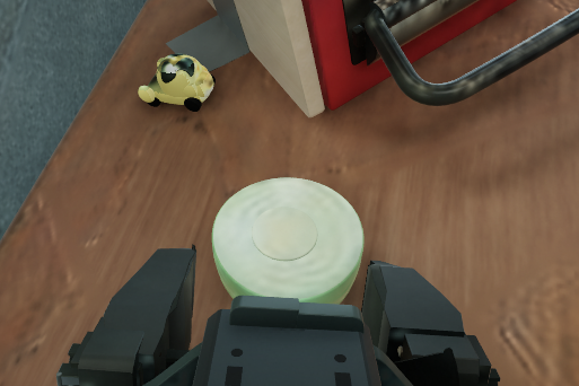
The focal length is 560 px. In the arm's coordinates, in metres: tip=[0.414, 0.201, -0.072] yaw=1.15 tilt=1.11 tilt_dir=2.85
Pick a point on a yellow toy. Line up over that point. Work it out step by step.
Yellow toy: pixel (193, 85)
Where the gripper would land: (282, 292)
Offset right in the image ≈ -0.046 m
Offset up in the image ≈ 0.129 m
Image right, in the arm's axes = (cos(yaw), sin(yaw)) = (cos(1.15), sin(1.15)) = (0.408, 0.913)
Image up, in the arm's axes = (-sin(yaw), cos(yaw)) = (-0.913, 0.408)
Move = offset right × image right + offset up × image up = -0.046 × (0.408, 0.913) + 0.129 × (-0.913, 0.408) = (-0.137, 0.011) m
New position = tip + move = (0.414, 0.201) + (-0.137, 0.011) = (0.277, 0.212) m
Distance to move = √((-0.137)² + 0.011²) = 0.137 m
Lined up already (within 0.02 m)? 0.137 ≥ 0.02, so no
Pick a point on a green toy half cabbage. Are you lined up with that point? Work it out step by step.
Green toy half cabbage: pixel (255, 251)
Where the gripper would land: (282, 292)
Offset right in the image ≈ -0.008 m
Offset up in the image ≈ 0.015 m
Image right, in the arm's axes = (cos(yaw), sin(yaw)) = (cos(1.15), sin(1.15)) = (0.408, 0.913)
Image up, in the arm's axes = (-sin(yaw), cos(yaw)) = (-0.913, 0.408)
Move = offset right × image right + offset up × image up = -0.008 × (0.408, 0.913) + 0.015 × (-0.913, 0.408) = (-0.017, -0.001) m
New position = tip + move = (0.414, 0.201) + (-0.017, -0.001) = (0.397, 0.200) m
Distance to move = √((-0.017)² + (-0.001)²) = 0.017 m
Lined up (within 0.02 m)? 0.017 < 0.02, so yes
